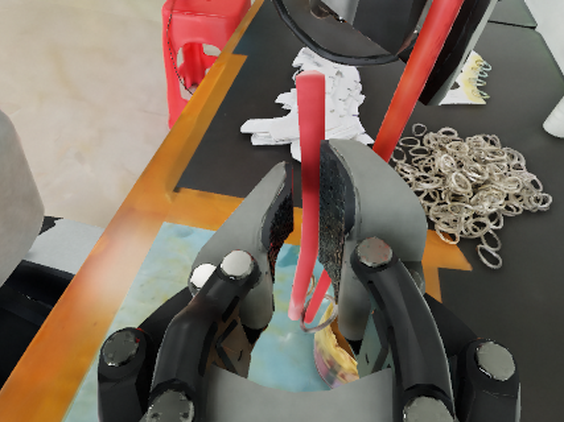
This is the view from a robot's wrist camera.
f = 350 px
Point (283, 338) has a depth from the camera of 312 mm.
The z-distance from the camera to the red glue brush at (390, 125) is 104 mm.
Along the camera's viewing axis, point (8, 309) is 664 mm out.
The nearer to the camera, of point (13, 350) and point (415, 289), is point (415, 289).
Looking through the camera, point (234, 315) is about 81 mm away.
